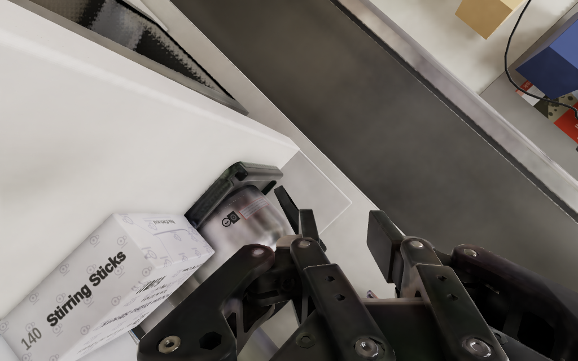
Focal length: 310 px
- Which of point column 194, row 88 and point column 145, row 100 has the smaller distance to the fingertips?
- Looks like point column 145, row 100.
- distance left right from fingers to point column 241, row 130?
- About 0.076 meters left, I think.
- How far in front of the end effector tip, along its axis, is point column 241, row 130?
- 0.192 meters more.
